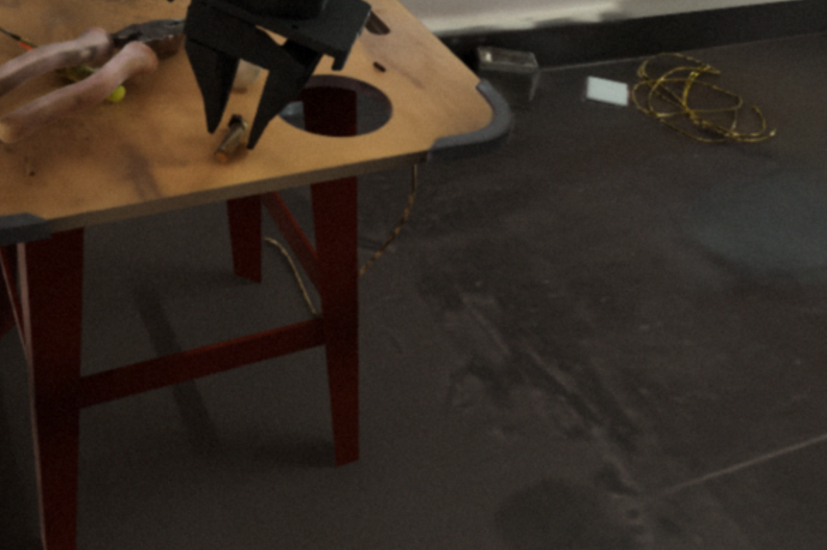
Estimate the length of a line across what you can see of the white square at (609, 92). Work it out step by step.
True size ≈ 8.1 cm
Edges: (584, 88), (626, 96)
Size in pixels = √((626 - 584)² + (96 - 88)²) = 43 px
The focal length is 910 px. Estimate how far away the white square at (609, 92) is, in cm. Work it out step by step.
Depth = focal length × true size / size in pixels = 910 × 8.1 / 43 = 171.4 cm
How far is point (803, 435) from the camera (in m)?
1.130
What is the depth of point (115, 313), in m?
1.161
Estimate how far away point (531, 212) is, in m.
1.429
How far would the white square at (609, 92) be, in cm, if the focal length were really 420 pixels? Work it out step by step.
Depth = focal length × true size / size in pixels = 420 × 8.1 / 43 = 79.1 cm
